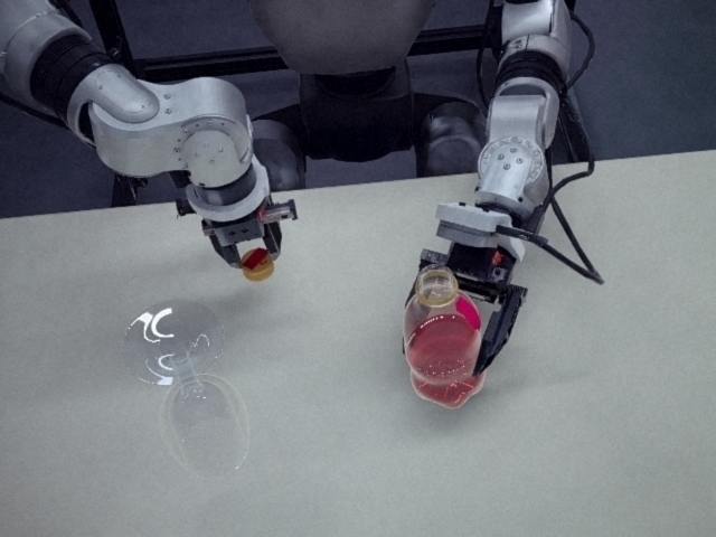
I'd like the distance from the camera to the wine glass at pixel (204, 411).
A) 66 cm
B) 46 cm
A
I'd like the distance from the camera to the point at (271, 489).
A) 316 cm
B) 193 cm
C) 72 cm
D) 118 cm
C
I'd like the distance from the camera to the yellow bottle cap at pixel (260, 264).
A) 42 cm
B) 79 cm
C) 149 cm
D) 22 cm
B
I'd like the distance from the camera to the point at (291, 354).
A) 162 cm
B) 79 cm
B
